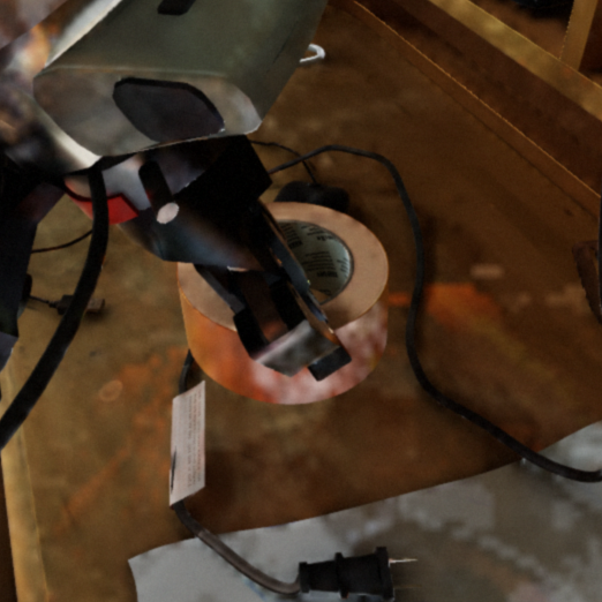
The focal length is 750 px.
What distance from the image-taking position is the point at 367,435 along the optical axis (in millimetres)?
439

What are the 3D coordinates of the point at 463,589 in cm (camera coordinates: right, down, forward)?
(7.9, 14.1, 36.8)

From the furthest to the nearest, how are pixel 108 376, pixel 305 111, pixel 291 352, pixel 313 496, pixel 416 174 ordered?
pixel 305 111
pixel 416 174
pixel 108 376
pixel 313 496
pixel 291 352

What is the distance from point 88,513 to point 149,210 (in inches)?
8.13

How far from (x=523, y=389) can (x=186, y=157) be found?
0.296 m

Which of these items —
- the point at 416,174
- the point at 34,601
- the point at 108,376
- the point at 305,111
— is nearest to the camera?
the point at 34,601

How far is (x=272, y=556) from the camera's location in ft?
1.239

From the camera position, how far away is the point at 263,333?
0.953ft

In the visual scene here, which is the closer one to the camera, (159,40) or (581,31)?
(159,40)

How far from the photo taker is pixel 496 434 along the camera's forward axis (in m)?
0.407

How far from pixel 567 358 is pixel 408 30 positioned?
1.573 feet

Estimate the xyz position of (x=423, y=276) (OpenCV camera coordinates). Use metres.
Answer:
(0.088, -0.018, 0.536)

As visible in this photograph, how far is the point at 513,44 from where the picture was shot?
0.478 meters

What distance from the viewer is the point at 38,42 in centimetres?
20.5

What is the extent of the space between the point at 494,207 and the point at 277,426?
0.281 metres

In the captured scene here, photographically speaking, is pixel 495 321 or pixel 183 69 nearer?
pixel 183 69

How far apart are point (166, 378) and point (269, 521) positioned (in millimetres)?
122

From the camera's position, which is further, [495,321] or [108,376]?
[495,321]

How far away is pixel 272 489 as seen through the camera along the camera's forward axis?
0.411m

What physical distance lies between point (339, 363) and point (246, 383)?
0.173 feet

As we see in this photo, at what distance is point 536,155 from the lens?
0.645 m

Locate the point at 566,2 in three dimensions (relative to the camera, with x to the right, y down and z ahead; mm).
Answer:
(171, -192, 485)

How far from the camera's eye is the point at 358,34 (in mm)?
866
